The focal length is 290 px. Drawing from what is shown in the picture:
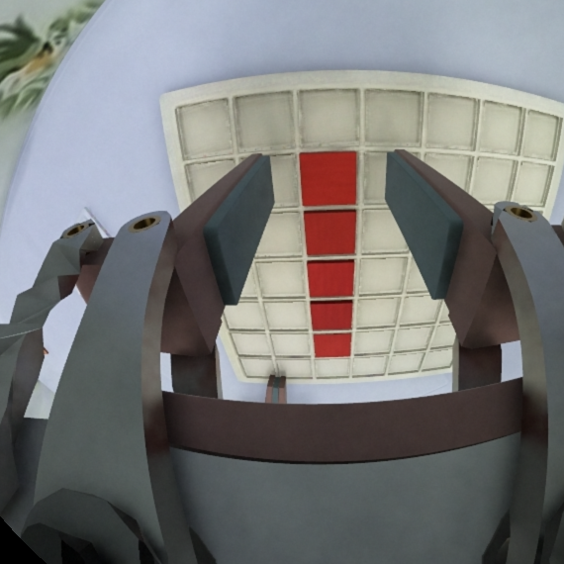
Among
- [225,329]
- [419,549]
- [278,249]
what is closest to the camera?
[419,549]

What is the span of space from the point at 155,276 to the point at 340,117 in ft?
0.372

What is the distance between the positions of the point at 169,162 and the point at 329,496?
14.9cm

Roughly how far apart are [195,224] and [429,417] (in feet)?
0.159

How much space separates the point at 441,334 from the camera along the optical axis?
185 millimetres

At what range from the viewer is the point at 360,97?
10.1 cm

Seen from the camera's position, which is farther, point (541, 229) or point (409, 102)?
point (409, 102)

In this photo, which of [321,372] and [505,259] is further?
[321,372]

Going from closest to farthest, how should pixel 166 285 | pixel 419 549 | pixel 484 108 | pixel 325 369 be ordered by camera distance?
pixel 419 549 → pixel 166 285 → pixel 484 108 → pixel 325 369

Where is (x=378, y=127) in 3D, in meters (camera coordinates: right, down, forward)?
(0.042, -0.069, 0.109)

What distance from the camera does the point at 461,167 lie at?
113mm

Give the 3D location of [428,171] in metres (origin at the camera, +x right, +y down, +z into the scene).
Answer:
(0.039, -0.030, 0.066)

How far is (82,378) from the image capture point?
0.019m

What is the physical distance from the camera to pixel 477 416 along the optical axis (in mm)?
17

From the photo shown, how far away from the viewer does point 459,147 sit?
10.8cm

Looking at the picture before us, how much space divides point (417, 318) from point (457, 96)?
0.139 meters

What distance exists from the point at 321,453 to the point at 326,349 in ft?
0.610

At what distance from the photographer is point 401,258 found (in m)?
0.150

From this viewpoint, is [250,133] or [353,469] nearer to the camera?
[353,469]

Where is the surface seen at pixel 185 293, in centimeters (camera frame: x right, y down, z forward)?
(-1.6, 0.2, 4.6)

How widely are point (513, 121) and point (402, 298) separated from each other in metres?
0.122

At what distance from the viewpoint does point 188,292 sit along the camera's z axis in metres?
0.047

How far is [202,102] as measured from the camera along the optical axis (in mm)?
110
